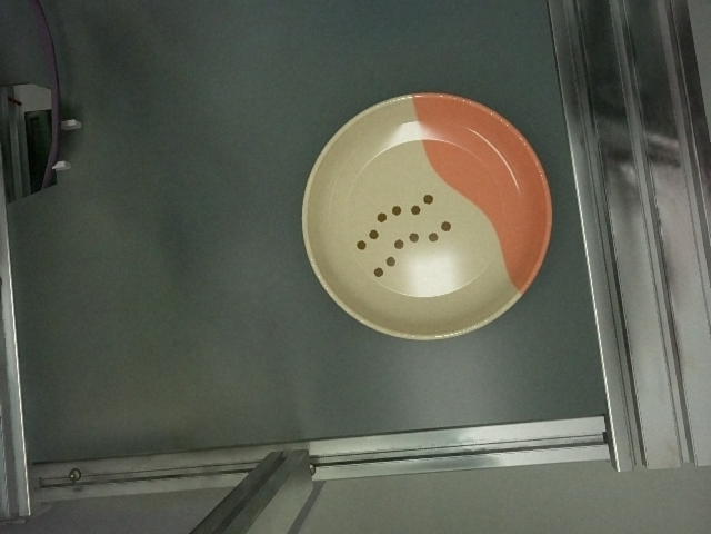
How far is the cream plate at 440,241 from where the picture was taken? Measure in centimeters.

35.3

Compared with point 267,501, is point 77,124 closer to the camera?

No.

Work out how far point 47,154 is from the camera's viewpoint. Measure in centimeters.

45.6

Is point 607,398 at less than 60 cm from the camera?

Yes.

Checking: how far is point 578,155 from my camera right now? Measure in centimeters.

36.3

